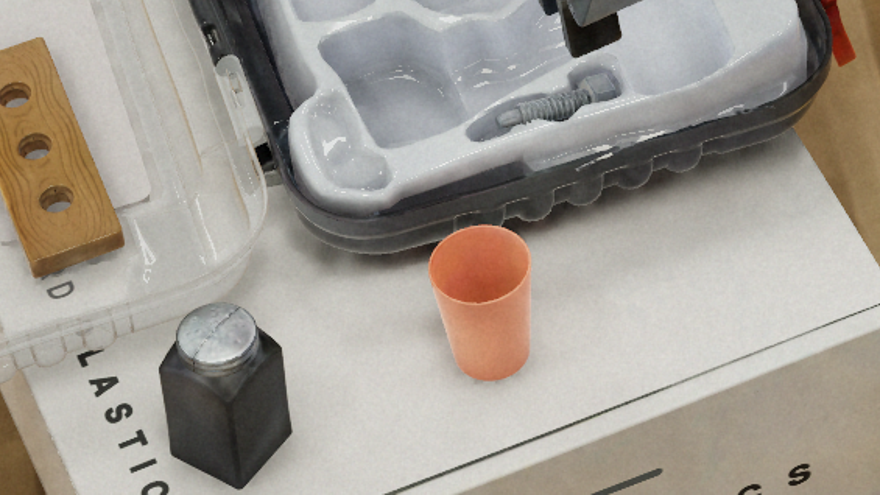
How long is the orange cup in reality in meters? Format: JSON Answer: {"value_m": 0.06}
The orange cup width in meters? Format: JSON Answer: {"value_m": 0.04}
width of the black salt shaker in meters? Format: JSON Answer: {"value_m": 0.05}
